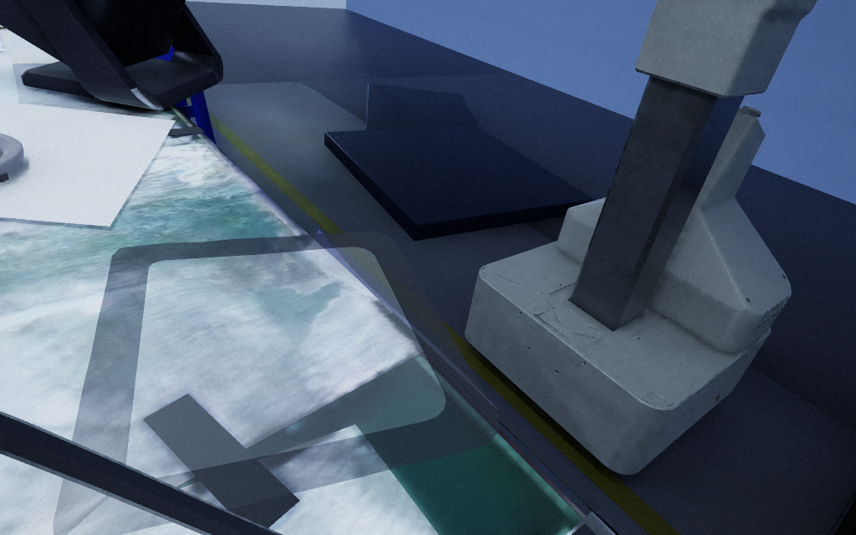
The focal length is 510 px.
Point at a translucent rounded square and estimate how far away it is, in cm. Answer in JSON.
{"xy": [384, 387], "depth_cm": 23.3}
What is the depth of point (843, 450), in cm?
120.1
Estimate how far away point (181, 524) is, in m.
0.09
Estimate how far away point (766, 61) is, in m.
0.80
